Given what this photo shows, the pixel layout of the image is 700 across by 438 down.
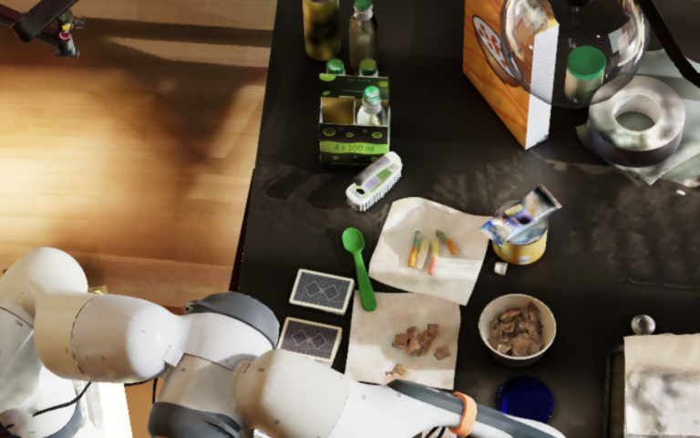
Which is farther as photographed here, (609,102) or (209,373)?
(609,102)

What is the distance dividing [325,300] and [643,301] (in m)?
0.487

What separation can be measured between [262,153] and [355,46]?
23.5 centimetres

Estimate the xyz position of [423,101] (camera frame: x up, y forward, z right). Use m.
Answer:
(0.193, 3.294, 0.121)

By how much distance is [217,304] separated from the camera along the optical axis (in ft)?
8.012

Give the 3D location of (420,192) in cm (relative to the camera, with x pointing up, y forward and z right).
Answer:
(4.1, 318.9, 11.3)

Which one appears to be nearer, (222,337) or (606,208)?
(222,337)

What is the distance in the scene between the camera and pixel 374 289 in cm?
308.8

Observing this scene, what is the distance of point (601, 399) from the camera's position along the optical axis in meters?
2.970

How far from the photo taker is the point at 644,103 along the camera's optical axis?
3247 mm

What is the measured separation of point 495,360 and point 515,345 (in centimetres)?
5.1

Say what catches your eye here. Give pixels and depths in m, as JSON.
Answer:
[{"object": "bottle", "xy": [358, 34], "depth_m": 3.249}, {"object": "white brush", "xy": [375, 186], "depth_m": 3.163}, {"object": "bowl", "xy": [513, 298], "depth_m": 3.004}, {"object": "paper towel", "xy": [460, 284], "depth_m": 3.086}]

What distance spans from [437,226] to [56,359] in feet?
2.789

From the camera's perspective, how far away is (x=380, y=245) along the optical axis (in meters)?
3.129

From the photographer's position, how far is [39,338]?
2494 millimetres

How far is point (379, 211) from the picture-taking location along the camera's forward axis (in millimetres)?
3171

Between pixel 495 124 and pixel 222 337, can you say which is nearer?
pixel 222 337

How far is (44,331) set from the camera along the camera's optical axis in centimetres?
248.9
